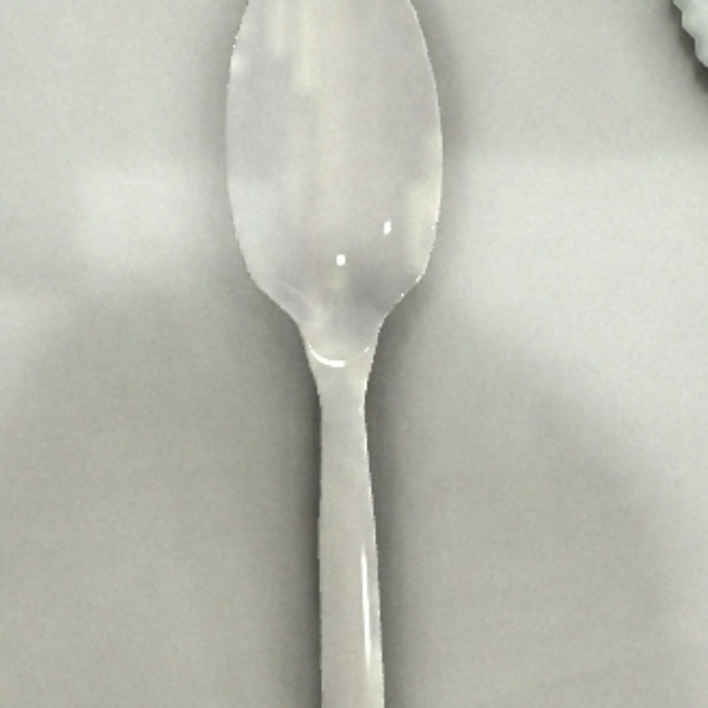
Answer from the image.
The z-distance from the camera to the spoon @ (368, 102) is 0.171 metres.
The distance from the spoon @ (368, 102) to point (109, 644) is 0.090 metres.
Seen from the camera, point (452, 91) lies at a depth of 0.174 metres.
Point (203, 296) appears at a camera distance of 0.177 metres.
The depth of point (286, 365) is 0.178 metres.
Looking through the camera, point (620, 368) is about 0.177 metres away.
